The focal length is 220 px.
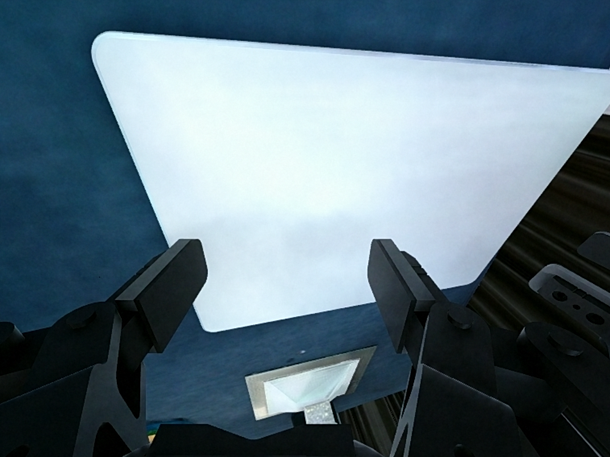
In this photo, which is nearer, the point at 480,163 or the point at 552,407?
the point at 552,407

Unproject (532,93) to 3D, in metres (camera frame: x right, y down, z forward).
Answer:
(0.134, -0.080, 0.131)

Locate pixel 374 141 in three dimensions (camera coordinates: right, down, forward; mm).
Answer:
(39, -49, 125)

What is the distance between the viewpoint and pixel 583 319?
128 millimetres

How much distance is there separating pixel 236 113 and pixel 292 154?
0.108 feet

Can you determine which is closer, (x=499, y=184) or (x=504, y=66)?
(x=504, y=66)

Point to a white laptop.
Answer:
(244,156)

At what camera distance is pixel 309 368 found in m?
0.328

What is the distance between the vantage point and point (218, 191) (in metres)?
0.122

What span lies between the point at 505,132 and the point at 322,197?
0.125 m

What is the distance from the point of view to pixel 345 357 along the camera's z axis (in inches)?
13.14

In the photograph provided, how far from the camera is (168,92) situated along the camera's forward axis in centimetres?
9.2

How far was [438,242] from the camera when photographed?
197 millimetres

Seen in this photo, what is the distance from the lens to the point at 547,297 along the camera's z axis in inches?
5.52

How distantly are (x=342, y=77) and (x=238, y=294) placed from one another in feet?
0.521

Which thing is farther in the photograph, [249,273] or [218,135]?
[249,273]

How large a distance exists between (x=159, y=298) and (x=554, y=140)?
0.252 meters

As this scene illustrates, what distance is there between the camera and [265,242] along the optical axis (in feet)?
0.495
